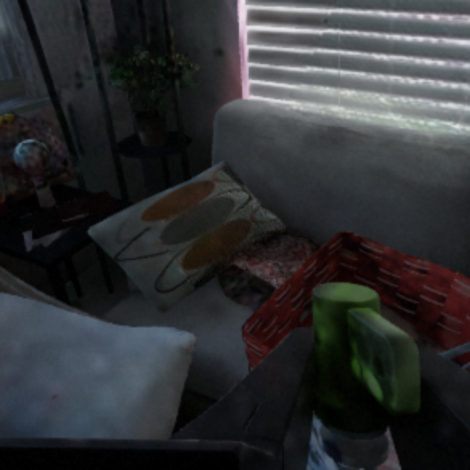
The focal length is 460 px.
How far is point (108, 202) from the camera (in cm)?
130.9
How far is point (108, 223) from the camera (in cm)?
110.4
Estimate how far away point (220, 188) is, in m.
1.31
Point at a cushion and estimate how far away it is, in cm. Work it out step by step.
Position in the image: (151, 230)
Endpoints: (161, 192), (217, 274)
Apparent size = √((217 - 161)² + (274 - 192)²) = 99 px
Real size ≈ 26.1 cm
Depth = focal length × real size / apparent size = 460 × 26.1 / 99 = 121.3 cm
